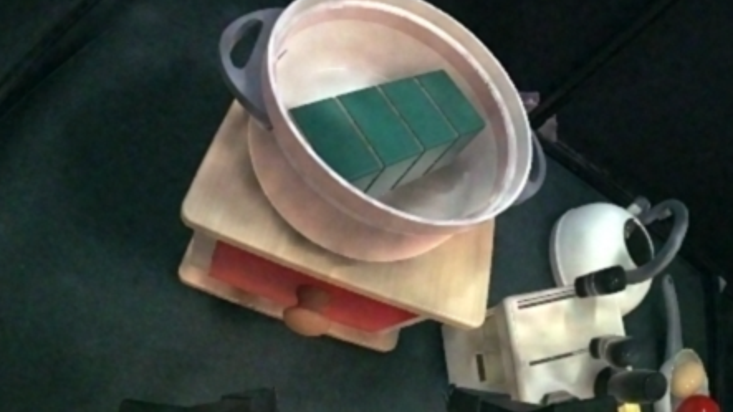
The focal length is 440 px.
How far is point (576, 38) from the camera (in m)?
0.352
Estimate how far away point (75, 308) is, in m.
0.224
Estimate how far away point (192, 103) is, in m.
0.313
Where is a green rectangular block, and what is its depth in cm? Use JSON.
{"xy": [426, 136], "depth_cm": 17.6}
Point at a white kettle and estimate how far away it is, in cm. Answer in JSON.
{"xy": [611, 227], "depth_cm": 34.8}
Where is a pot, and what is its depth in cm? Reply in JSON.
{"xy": [292, 55], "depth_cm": 19.8}
